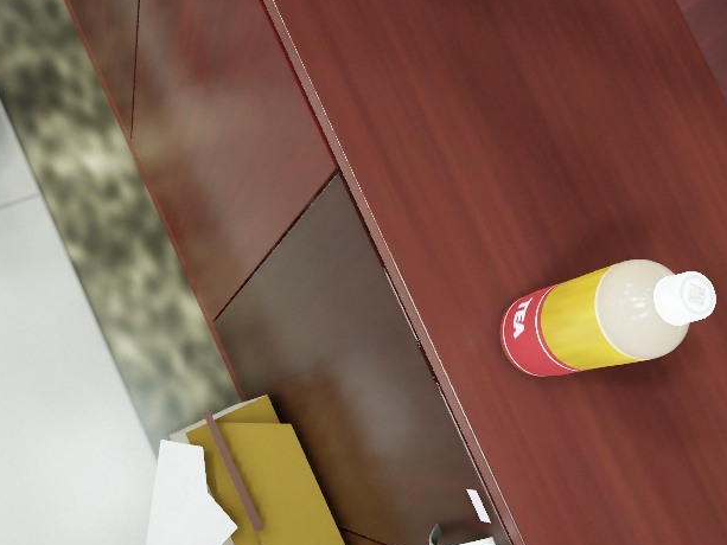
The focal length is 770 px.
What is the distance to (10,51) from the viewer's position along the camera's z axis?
4.846 feet

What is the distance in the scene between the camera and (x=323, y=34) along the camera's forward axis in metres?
0.619

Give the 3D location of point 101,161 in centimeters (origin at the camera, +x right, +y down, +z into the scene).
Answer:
(-50.6, -21.4, 148.6)

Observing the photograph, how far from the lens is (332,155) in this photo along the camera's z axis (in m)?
0.622

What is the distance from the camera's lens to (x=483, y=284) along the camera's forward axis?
2.021 ft

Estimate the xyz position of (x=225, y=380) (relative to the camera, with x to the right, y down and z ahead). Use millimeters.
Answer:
(-264, 208, 1471)

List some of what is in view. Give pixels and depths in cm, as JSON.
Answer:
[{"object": "tea bottle", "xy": [592, 322], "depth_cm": 48.9}]

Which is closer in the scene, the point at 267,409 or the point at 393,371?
the point at 393,371

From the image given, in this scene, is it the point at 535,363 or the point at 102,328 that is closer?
the point at 535,363

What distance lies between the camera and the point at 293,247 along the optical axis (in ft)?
2.631

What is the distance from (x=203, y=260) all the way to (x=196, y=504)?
39.8cm

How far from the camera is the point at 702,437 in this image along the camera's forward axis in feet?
2.131

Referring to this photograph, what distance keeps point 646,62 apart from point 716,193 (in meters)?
0.139

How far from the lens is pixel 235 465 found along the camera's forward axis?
3.579 ft

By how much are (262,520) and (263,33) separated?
0.706 metres

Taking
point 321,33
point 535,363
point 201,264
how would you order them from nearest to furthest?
point 535,363 < point 321,33 < point 201,264

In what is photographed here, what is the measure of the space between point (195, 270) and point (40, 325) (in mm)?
303

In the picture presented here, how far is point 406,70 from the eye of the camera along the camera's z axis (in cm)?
63.6
